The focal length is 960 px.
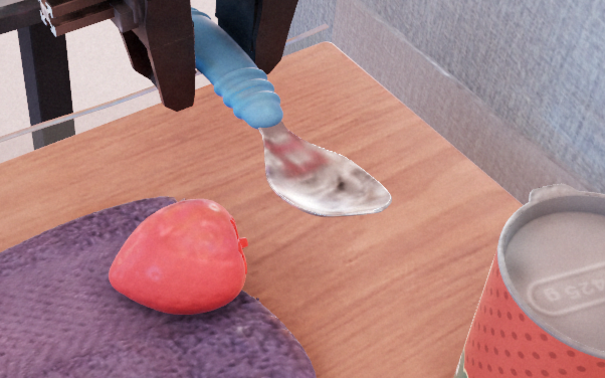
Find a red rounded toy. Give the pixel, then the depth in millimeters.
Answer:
[197, 270], 316 millimeters

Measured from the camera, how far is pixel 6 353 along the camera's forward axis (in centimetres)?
31.9

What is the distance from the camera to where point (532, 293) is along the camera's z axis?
28.2 cm

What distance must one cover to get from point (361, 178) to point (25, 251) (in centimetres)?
13.3

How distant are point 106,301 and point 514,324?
0.144 metres

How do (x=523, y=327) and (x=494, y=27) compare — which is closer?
(x=523, y=327)

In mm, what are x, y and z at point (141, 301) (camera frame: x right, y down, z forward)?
(-54, 38, 327)

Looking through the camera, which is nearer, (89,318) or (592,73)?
(89,318)

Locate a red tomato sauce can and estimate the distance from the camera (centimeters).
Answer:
(570, 259), 29.3 centimeters

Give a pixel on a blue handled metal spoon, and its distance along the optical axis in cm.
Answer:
(303, 181), 29.0 cm

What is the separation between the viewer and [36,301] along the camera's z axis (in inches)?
13.21

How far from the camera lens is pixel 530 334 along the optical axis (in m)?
0.270

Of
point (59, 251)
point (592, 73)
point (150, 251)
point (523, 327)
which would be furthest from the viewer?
point (592, 73)

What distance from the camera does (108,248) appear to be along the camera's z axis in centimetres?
35.7

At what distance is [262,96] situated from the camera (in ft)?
0.984

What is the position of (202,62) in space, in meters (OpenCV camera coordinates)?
(-0.032, -0.040, 0.305)

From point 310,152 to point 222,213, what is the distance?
1.77 inches

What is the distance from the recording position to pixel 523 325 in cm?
27.1

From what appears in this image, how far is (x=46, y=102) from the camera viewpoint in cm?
68.8

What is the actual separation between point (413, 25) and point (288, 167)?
1.122ft
